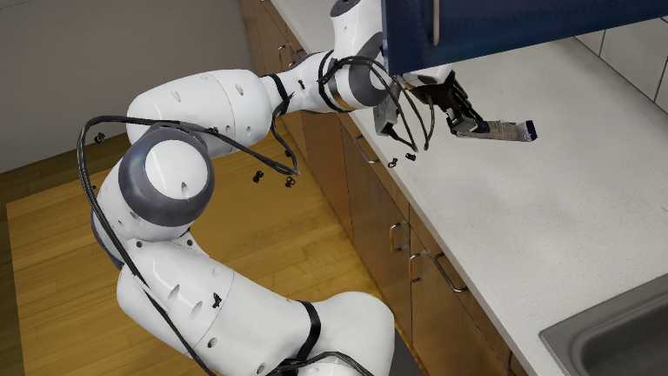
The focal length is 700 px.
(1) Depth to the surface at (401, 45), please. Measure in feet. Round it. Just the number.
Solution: 3
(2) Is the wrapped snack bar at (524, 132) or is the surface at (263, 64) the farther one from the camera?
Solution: surface at (263, 64)
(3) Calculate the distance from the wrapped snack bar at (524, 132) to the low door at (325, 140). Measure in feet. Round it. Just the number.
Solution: 3
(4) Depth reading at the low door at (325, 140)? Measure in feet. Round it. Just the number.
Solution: 7
